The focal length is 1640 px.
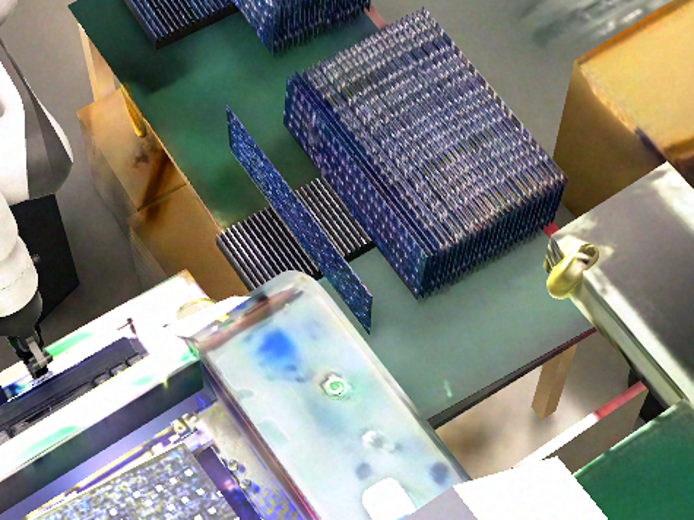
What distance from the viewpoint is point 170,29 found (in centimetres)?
259.7

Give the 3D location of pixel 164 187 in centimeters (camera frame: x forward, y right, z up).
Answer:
(272.8, -30.4, 12.0)

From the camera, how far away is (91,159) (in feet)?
9.520

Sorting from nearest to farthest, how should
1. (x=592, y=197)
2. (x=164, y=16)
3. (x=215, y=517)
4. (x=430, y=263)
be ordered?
(x=215, y=517) → (x=430, y=263) → (x=164, y=16) → (x=592, y=197)

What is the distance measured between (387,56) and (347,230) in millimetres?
267

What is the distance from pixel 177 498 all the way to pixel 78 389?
11.39 inches

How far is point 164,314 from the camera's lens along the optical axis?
6.963ft

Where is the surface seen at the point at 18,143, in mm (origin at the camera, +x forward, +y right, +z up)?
(1809, -364, 129)

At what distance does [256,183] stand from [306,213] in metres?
0.173

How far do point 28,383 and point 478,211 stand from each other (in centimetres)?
68.3

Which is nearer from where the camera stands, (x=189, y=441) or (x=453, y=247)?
(x=189, y=441)

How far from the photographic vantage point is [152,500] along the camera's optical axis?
1.823 m

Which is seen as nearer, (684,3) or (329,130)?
(329,130)

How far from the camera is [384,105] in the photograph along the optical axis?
7.858 ft

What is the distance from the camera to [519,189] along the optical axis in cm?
233.5

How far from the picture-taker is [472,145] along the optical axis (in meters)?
2.378

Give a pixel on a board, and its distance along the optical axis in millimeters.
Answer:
(553, 195), 2360 millimeters

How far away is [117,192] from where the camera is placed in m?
2.806
